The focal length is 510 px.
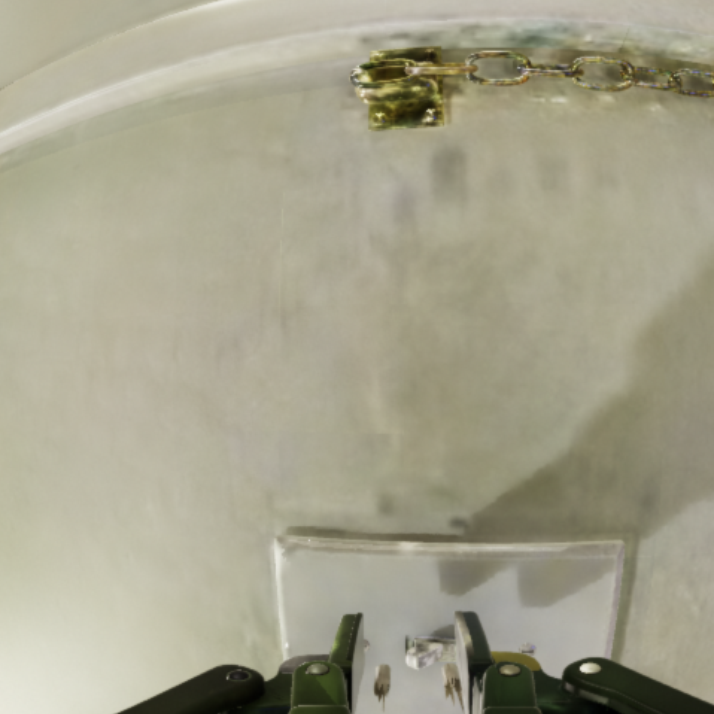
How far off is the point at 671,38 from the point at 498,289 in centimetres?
12.3

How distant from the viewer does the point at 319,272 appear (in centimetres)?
17.8

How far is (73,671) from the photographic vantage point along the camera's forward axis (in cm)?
20.2

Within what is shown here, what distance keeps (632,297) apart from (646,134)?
0.064 meters

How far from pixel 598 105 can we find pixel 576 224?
5.1cm

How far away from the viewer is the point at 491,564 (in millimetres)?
154

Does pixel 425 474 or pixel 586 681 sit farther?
pixel 425 474

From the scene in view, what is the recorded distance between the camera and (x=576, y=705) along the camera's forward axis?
86mm

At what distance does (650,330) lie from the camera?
0.151 metres

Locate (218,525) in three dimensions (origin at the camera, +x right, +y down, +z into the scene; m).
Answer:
(-0.054, 0.064, 0.184)

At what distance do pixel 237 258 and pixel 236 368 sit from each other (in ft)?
0.136

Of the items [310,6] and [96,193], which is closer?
[310,6]

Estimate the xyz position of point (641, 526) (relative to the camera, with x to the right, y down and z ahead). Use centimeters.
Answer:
(9.8, 5.8, 14.8)

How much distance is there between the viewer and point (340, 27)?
0.535ft

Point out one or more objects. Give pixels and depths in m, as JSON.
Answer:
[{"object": "door chain hardware", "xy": [410, 105], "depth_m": 0.171}]

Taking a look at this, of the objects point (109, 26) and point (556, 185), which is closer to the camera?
point (556, 185)

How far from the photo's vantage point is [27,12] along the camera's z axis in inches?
9.32

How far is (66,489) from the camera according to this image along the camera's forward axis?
203 millimetres
